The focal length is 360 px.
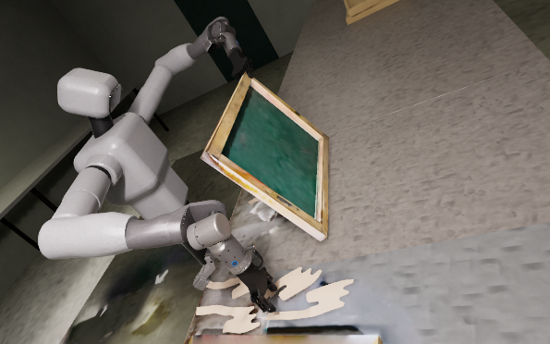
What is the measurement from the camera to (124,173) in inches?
45.53

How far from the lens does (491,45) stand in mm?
1324

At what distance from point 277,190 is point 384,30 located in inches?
54.17

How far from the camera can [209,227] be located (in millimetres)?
741

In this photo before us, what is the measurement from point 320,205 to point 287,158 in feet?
0.631

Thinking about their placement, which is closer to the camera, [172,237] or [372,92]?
[172,237]

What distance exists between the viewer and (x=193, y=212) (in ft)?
2.601

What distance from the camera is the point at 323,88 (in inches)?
70.73

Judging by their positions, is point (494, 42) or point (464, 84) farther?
point (494, 42)

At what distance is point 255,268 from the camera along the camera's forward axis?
2.740ft

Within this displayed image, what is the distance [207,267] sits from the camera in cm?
83.9

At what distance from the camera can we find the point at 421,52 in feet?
5.112

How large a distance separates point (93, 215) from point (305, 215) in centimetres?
52.2

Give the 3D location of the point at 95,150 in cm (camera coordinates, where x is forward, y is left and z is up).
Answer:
(112.3, 55.1, 6.7)

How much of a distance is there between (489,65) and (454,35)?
0.351 meters

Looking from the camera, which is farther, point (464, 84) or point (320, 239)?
point (464, 84)

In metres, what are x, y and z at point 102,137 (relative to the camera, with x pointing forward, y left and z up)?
(1.161, 0.550, 0.110)
